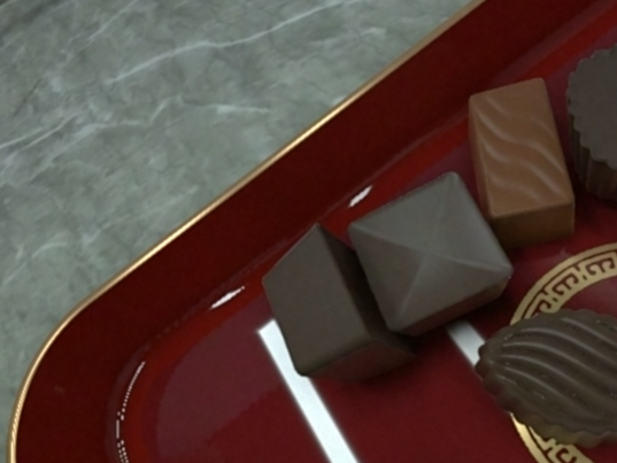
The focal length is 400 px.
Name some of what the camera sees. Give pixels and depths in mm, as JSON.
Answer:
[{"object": "dark chocolate", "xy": [602, 362], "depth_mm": 55}, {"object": "square chocolate", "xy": [430, 277], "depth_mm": 77}, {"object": "brown rectangular chocolate", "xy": [515, 128], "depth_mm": 84}]

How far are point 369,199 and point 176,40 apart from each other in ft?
0.390

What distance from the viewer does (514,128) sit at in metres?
0.084

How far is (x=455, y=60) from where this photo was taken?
10.2cm

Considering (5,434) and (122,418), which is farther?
(5,434)

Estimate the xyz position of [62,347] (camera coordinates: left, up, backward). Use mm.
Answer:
(55, -30, -109)

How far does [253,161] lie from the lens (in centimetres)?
14.0

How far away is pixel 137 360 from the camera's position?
0.388 feet

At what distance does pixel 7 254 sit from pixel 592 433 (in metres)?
0.191

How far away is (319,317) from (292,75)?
0.103 meters

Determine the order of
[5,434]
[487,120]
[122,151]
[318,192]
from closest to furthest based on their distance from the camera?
1. [487,120]
2. [318,192]
3. [5,434]
4. [122,151]

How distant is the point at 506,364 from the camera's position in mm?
63

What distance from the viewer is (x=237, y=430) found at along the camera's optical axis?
96 millimetres

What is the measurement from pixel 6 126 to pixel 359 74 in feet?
0.516

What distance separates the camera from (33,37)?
0.787ft

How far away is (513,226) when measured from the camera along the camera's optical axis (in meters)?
0.079

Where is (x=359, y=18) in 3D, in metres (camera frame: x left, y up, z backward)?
(-0.021, 0.068, -0.149)

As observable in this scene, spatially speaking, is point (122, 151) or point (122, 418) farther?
point (122, 151)
